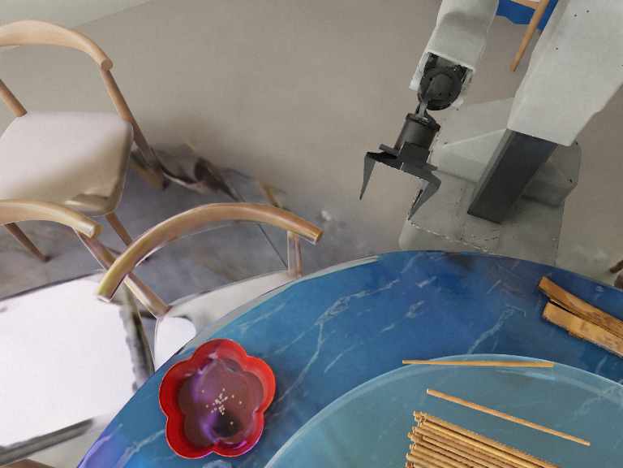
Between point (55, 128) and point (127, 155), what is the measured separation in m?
0.278

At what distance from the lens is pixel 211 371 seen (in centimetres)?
74.1

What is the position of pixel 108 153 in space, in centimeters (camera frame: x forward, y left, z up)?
(143.2, 67.1, 26.6)

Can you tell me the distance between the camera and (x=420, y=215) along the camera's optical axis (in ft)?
4.964

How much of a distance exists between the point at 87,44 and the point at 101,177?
15.51 inches

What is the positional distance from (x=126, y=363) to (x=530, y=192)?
138.9 centimetres

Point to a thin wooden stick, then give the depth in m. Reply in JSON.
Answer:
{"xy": [462, 448], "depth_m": 0.643}

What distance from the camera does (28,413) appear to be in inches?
39.71

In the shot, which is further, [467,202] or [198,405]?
[467,202]

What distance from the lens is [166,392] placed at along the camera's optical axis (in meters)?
0.707

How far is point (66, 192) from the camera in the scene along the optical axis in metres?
1.349

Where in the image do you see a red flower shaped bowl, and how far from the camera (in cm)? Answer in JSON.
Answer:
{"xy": [225, 387], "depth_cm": 72.8}

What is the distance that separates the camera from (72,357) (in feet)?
3.524

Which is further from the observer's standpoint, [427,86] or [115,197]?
[115,197]

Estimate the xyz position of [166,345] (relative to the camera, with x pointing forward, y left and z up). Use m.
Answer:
(1.106, 0.369, -0.284)

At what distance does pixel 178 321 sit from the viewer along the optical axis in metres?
1.137

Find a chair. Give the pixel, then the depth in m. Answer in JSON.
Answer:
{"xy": [188, 311], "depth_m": 1.150}

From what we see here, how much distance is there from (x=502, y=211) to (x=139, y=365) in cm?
118.9

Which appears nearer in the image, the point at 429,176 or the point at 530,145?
the point at 429,176

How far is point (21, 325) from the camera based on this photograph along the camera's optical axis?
1115 millimetres
